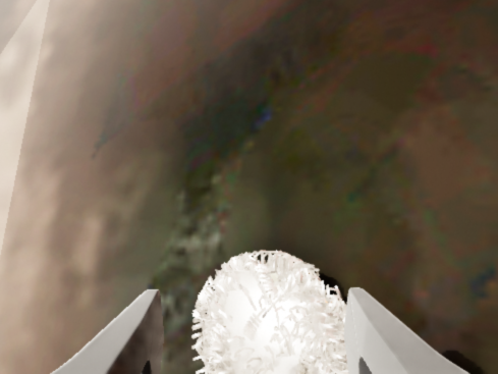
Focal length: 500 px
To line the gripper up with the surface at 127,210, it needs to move 53 mm left.
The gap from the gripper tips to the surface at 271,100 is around 89 mm.
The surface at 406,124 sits 74 mm from the gripper's fingertips.
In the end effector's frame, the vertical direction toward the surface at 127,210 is down.
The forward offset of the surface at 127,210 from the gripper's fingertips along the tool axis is 96 mm.
